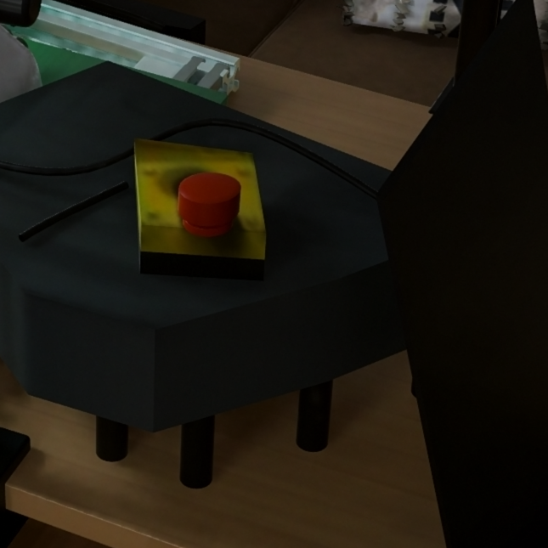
Q1. depth of the thin black panel at (513, 344)
A1. ~4.5 feet

Q2. Estimate how far from the lens pixel (239, 185) is.
A2. ~4.7 feet

Q3. Depth of pixel (109, 138) from the viewer?
A3. ~5.3 feet

Q4. How distant is the thin black panel at (513, 344) from pixel (109, 138)?
A4. ~1.3 feet

Q5. Find the depth of pixel (267, 392).
A5. ~4.9 feet

Q6. Give me the direct distance from pixel (239, 185) to pixel (356, 339).
A6. ~0.5 feet

